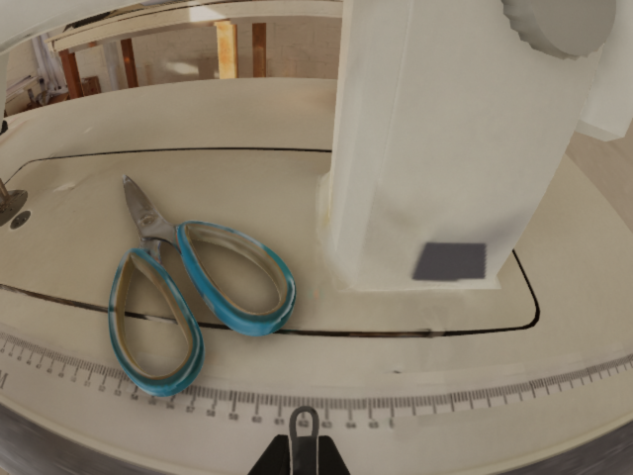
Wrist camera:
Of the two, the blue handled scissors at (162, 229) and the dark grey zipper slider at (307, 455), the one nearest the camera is the dark grey zipper slider.
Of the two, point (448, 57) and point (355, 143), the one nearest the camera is point (448, 57).
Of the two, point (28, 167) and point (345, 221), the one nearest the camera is point (345, 221).
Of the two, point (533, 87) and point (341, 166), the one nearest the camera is point (533, 87).
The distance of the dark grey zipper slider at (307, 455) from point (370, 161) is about 106 mm.
